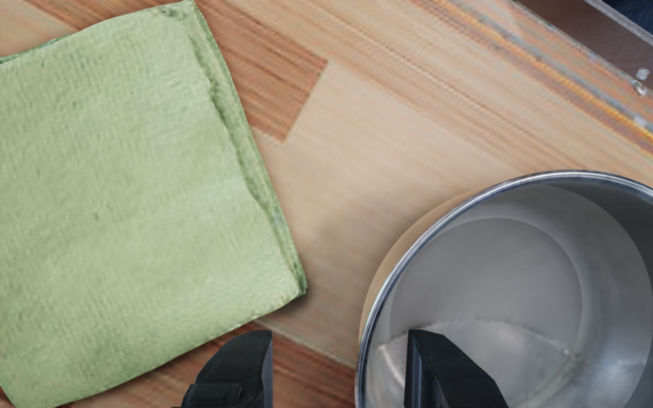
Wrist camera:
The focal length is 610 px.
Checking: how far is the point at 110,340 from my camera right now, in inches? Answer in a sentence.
In camera coordinates, the point at 110,340 has a depth of 7.8in.

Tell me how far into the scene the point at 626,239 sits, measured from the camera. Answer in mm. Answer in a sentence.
The z-distance from the camera to the point at 626,239 is 211mm.

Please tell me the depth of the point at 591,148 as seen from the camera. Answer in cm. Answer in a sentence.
From the viewpoint of this photo, the point at 591,148 is 22.3cm away.

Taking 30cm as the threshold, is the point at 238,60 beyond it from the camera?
no

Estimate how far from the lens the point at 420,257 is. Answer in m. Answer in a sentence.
The point at 420,257 appears at a camera distance of 0.218m.

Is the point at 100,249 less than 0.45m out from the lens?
yes

